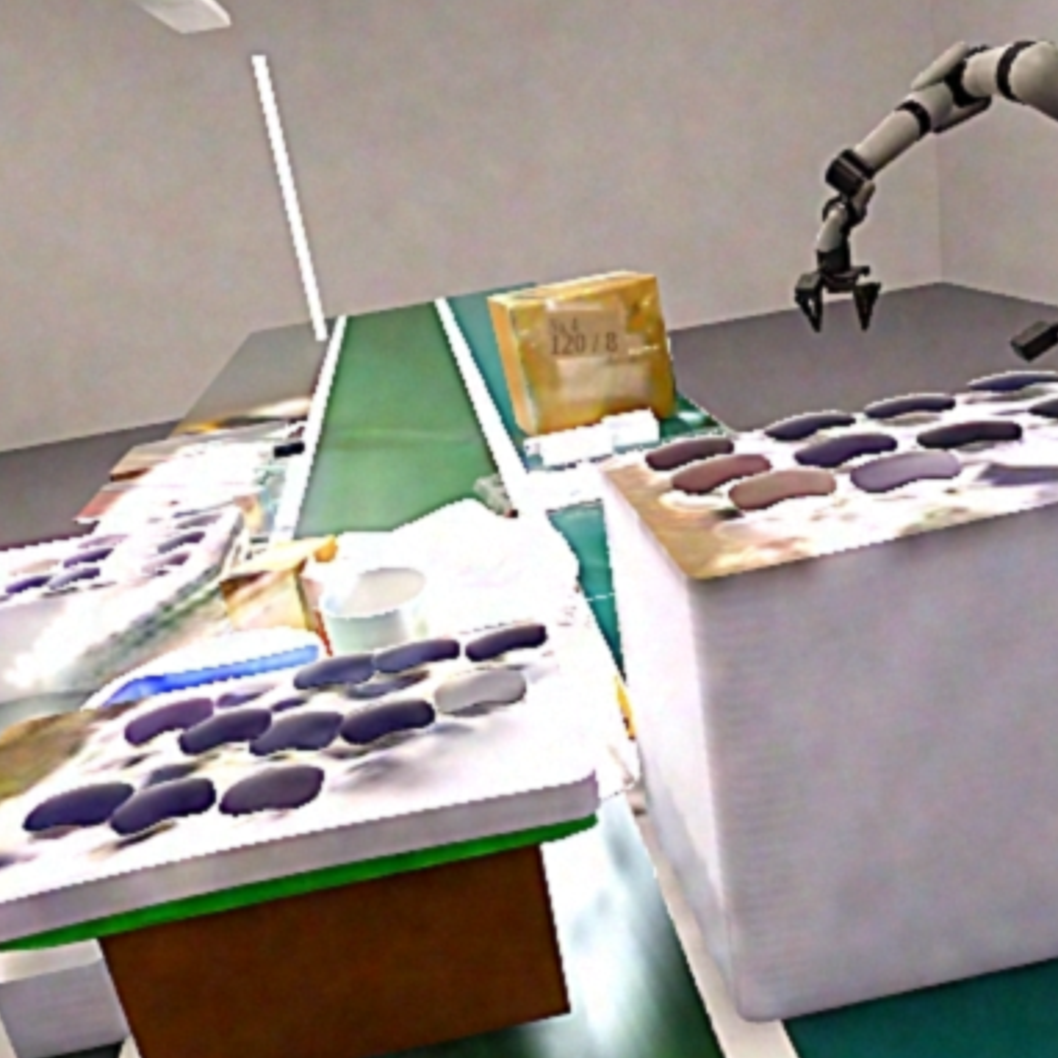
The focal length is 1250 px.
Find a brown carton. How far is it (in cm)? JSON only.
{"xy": [375, 967], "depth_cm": 86.5}
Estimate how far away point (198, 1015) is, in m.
0.86
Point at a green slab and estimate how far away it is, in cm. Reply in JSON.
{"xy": [300, 884], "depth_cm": 81.5}
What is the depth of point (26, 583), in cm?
167.8
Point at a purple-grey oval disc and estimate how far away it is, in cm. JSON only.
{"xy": [873, 480], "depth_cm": 82.2}
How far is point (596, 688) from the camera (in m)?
1.32
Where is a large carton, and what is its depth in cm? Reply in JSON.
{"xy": [569, 364], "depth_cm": 255.5}
